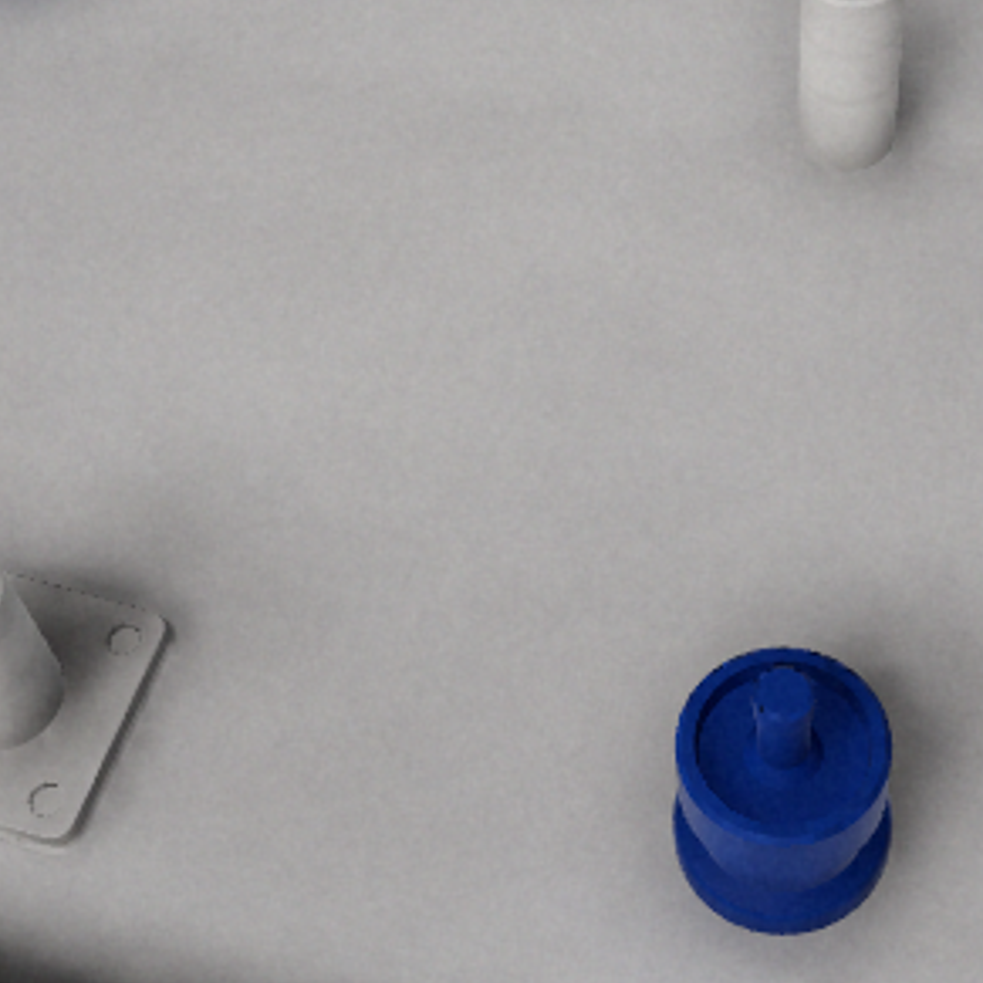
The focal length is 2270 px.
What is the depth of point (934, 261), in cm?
17.2
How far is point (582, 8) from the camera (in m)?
0.187
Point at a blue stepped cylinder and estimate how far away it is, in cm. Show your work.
Pixel: (754, 768)
Endpoints: (782, 646), (782, 935)
Apparent span = 935 − 646 = 289 px
True span ≈ 1.9 cm
Depth = focal length × true span ÷ apparent span = 2270 × 1.9 ÷ 289 = 14.9 cm
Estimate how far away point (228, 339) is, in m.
0.172
